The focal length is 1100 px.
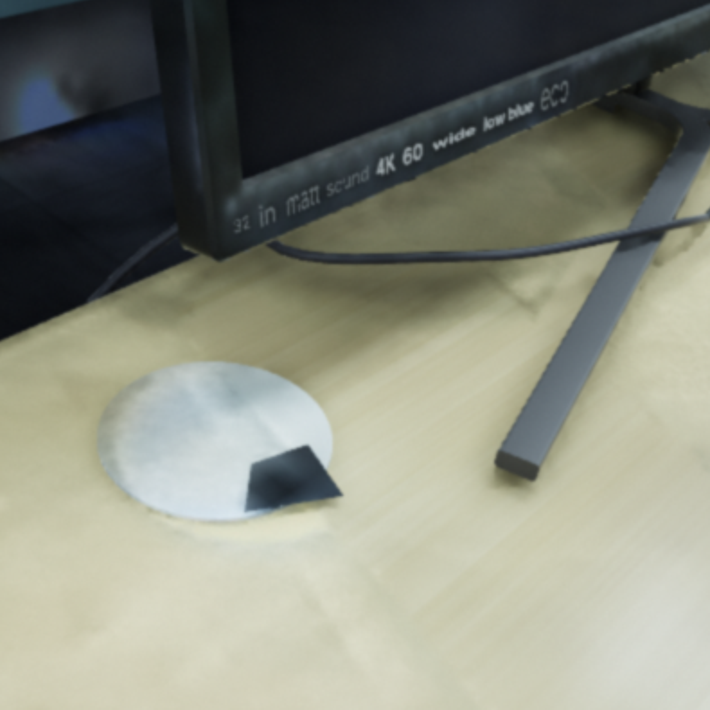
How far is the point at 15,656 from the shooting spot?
291mm

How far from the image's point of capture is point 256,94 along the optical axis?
31.2cm

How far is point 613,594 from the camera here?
0.334 m

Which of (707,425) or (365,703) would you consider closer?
(365,703)

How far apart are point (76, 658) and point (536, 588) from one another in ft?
0.444

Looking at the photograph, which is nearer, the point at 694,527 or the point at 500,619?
the point at 500,619

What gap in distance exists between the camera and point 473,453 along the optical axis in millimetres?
378

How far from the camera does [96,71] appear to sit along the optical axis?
79.0 centimetres

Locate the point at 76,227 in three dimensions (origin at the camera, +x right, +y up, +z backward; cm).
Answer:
(-47.7, 21.8, -190.9)

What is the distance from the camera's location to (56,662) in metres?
0.292

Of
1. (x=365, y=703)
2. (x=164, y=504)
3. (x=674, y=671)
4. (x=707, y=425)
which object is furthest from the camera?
(x=707, y=425)

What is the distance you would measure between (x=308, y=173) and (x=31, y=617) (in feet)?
0.492

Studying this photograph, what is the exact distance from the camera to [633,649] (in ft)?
1.044

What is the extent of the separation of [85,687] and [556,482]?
16.8cm

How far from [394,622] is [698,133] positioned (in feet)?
1.188

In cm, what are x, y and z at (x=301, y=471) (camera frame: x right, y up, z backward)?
(-1.7, -3.8, -35.5)

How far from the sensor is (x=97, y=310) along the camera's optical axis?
416 mm
